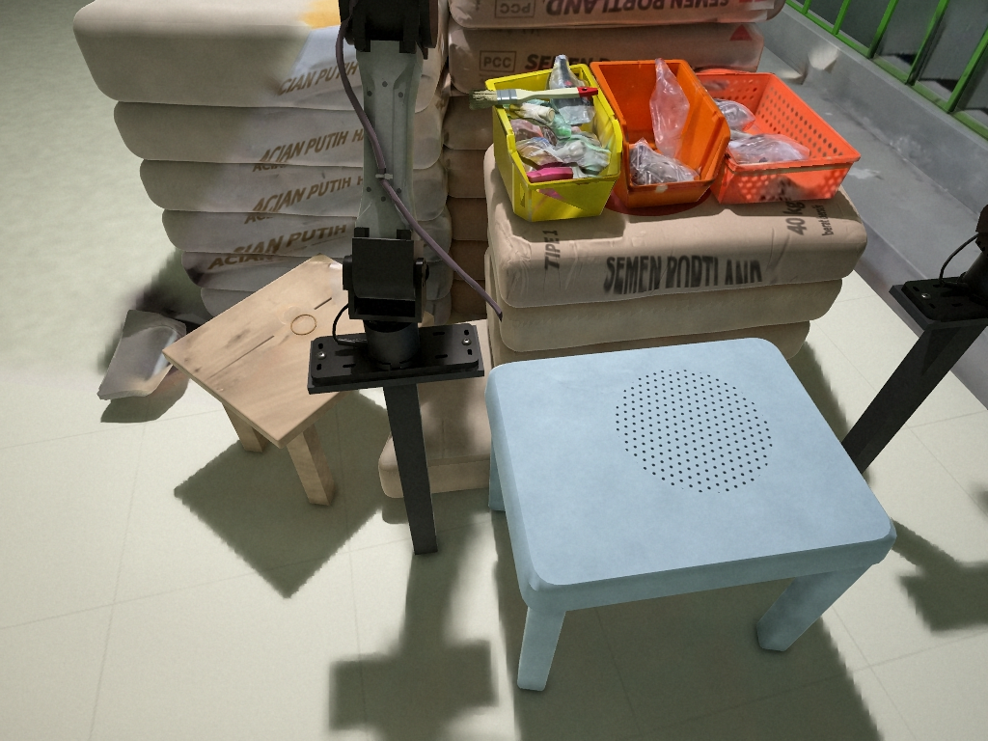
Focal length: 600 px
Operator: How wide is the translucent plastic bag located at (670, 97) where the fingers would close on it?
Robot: 0.066 m
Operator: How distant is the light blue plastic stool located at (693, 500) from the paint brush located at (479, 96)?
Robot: 0.650 m
